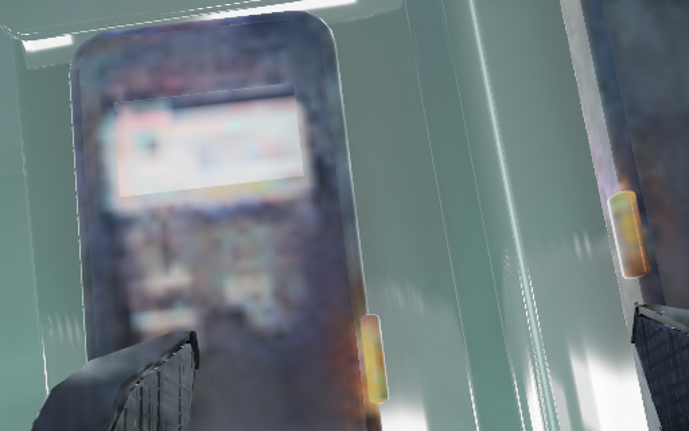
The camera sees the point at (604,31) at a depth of 13.5 centimetres.
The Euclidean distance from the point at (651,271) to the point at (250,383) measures 6.6 centimetres.
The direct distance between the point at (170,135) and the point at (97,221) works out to 1.8 centimetres.
